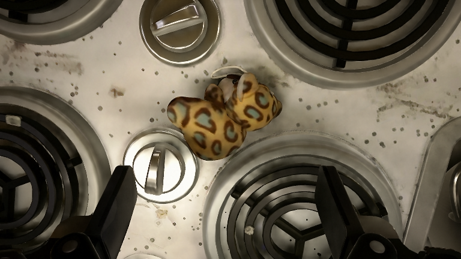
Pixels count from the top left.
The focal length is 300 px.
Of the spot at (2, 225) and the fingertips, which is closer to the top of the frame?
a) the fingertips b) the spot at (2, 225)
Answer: a
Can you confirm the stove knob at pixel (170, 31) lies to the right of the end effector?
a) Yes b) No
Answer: b
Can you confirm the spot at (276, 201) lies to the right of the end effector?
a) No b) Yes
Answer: b
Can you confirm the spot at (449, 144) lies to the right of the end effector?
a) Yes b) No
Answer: a
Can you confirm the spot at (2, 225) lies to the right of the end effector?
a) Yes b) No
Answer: b
